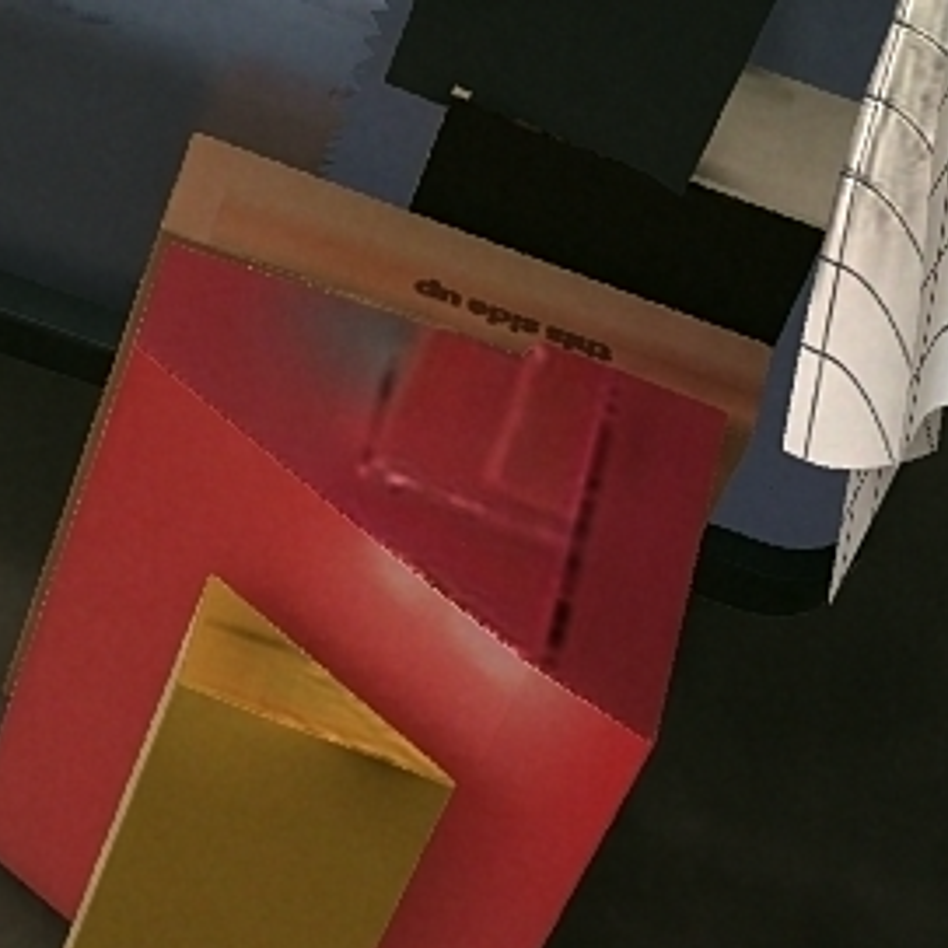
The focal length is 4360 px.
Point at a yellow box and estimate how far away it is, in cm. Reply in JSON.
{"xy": [204, 876], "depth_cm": 188.4}
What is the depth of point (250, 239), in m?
1.890
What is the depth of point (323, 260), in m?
1.895
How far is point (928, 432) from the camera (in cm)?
145.5
